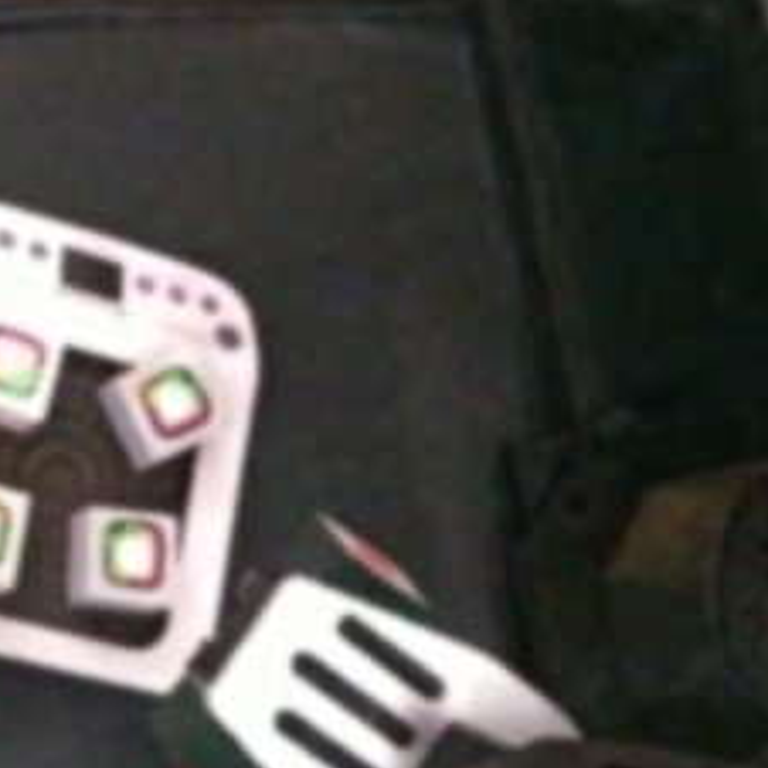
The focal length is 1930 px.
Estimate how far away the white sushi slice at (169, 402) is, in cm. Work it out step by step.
Actual span ≈ 4.1 cm
Opposite edges: (115, 430), (208, 384)
Span in pixels = √((208 - 115)² + (430 - 384)²) = 104 px
Depth = focal length × actual span / span in pixels = 1930 × 4.1 / 104 = 76.1 cm
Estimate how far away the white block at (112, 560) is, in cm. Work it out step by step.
Actual span ≈ 4.2 cm
Opposite edges: (68, 560), (176, 560)
Span in pixels = 176 - 68 = 108 px
Depth = focal length × actual span / span in pixels = 1930 × 4.2 / 108 = 75.1 cm
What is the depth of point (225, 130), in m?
0.86
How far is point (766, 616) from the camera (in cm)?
79.9
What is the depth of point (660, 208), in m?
0.95
